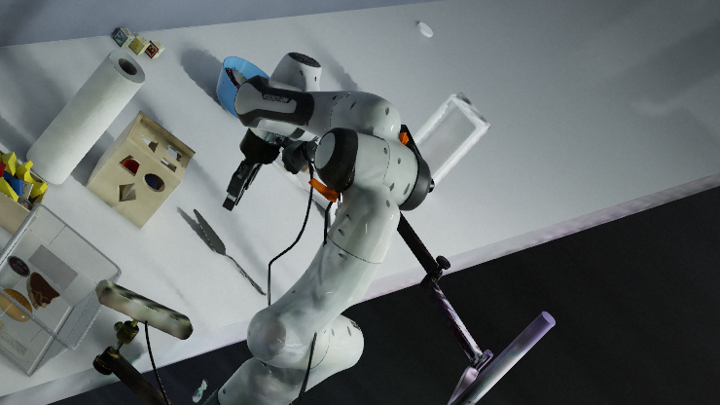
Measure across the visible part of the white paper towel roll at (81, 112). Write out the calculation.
Real span ≈ 8.8 cm
Edges: (68, 102), (104, 131)
Span in the image = √((104 − 68)² + (131 − 102)²) = 46 px
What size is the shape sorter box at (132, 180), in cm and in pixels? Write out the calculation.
Real span ≈ 19.7 cm
Edges: (111, 208), (170, 132)
Span in the image = √((170 − 111)² + (208 − 132)²) = 96 px
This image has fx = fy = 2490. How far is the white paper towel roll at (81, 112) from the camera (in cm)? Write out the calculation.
Depth = focal length × real span / span in the image = 2490 × 8.8 / 46 = 476.3 cm
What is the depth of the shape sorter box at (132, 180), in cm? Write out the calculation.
Depth = focal length × real span / span in the image = 2490 × 19.7 / 96 = 511.0 cm
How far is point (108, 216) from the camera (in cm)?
487.1
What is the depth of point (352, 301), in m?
4.39
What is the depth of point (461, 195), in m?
6.03
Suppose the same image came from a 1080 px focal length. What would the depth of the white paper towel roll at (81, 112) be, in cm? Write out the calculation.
Depth = focal length × real span / span in the image = 1080 × 8.8 / 46 = 206.6 cm
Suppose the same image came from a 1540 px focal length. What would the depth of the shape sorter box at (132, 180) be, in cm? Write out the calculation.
Depth = focal length × real span / span in the image = 1540 × 19.7 / 96 = 316.0 cm
